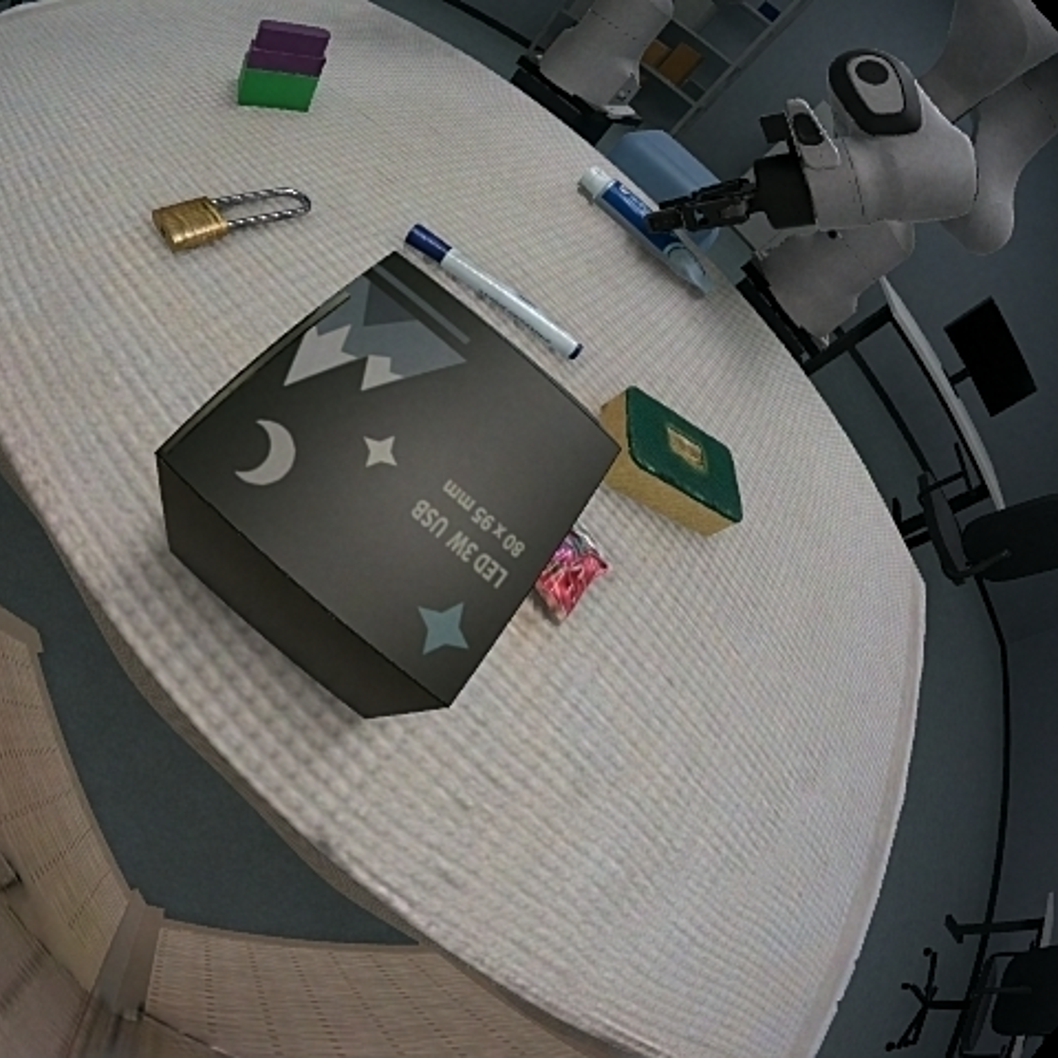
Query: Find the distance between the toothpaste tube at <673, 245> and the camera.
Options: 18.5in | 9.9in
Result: 18.5in
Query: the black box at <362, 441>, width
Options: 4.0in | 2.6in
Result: 4.0in
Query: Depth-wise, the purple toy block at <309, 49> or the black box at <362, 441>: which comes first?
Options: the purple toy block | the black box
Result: the black box
